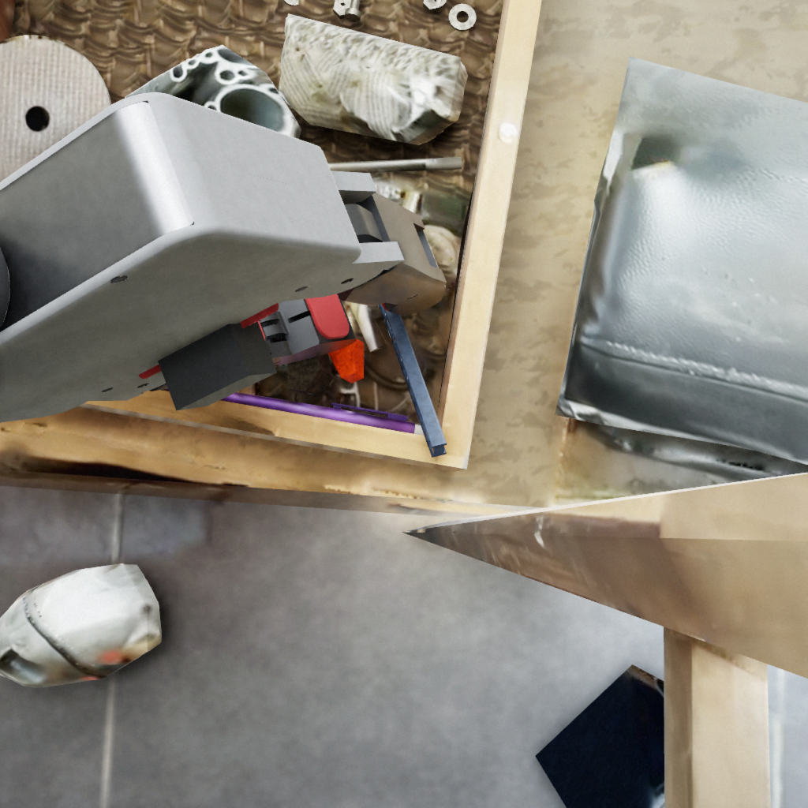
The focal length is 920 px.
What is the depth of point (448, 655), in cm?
58.1
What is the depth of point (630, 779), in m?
0.568
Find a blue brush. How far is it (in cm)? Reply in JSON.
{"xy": [435, 432], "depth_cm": 49.9}
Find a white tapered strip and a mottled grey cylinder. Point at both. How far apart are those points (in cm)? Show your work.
White tapered strip: pixel (368, 330), depth ≈ 58.7 cm
Mottled grey cylinder: pixel (313, 72), depth ≈ 55.4 cm
Difference across the image ≈ 15.6 cm
Depth difference = 58.7 - 55.4 = 3.3 cm
Distance = √(difference across the image² + depth difference²) = √(15.6² + 3.3²) = 15.9 cm
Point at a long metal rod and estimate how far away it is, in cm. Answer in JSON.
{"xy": [391, 165], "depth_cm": 59.9}
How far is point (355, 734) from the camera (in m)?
0.575
